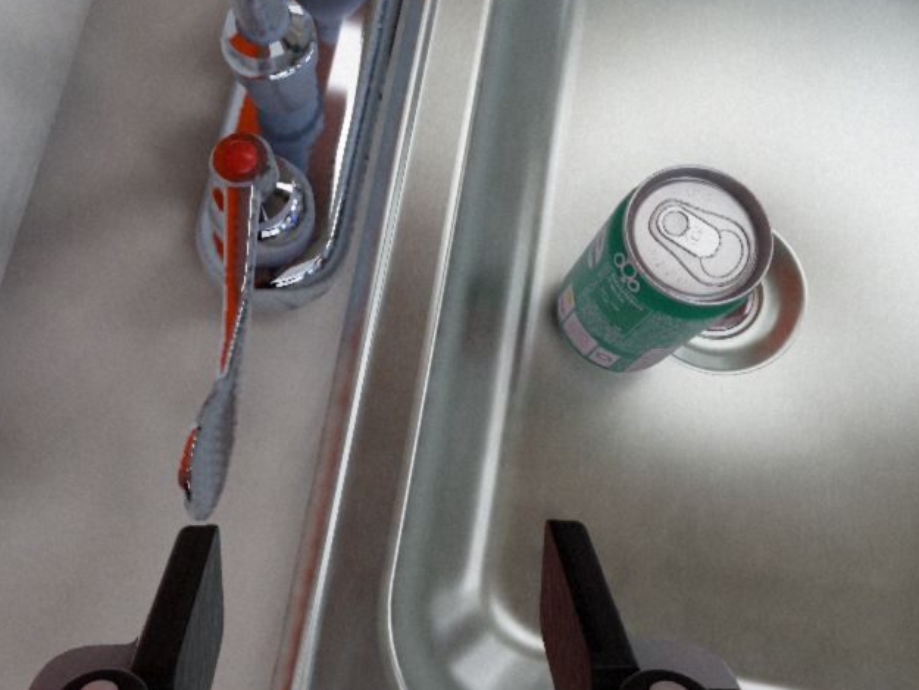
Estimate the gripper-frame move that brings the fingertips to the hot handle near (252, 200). 3.6 cm to the left, 3.6 cm up and 12.5 cm forward.
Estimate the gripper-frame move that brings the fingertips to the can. 11.3 cm to the right, 0.1 cm up and 18.0 cm forward.
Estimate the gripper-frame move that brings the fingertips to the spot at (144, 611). 7.4 cm to the left, 9.6 cm down and 11.5 cm forward.
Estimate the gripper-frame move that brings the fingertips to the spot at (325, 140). 1.7 cm to the left, 4.5 cm up and 18.3 cm forward.
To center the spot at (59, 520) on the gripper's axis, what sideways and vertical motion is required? 10.5 cm to the left and 7.3 cm down.
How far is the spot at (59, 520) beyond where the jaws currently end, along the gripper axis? 13.3 cm.
